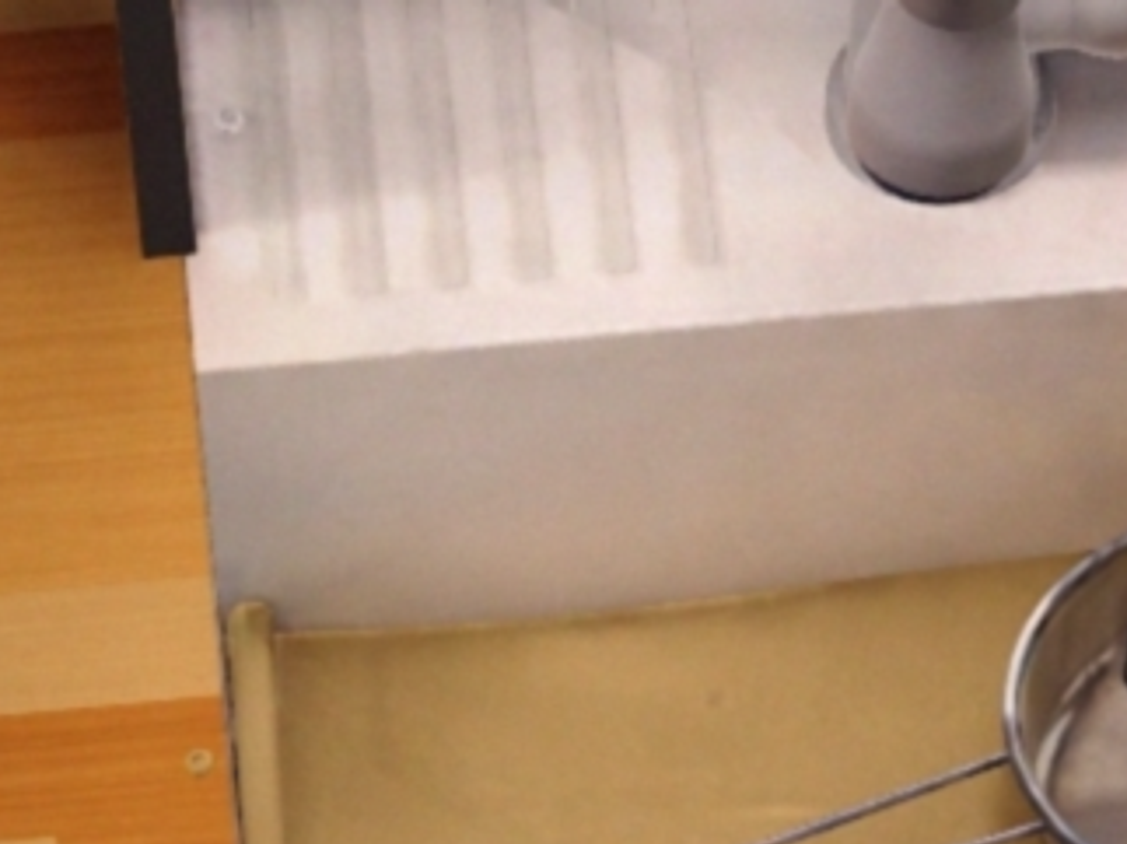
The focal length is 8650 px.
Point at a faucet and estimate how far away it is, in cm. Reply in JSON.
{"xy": [922, 141], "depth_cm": 163.7}
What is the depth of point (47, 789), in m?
1.744
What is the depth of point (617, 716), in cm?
187.1
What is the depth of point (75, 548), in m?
1.778
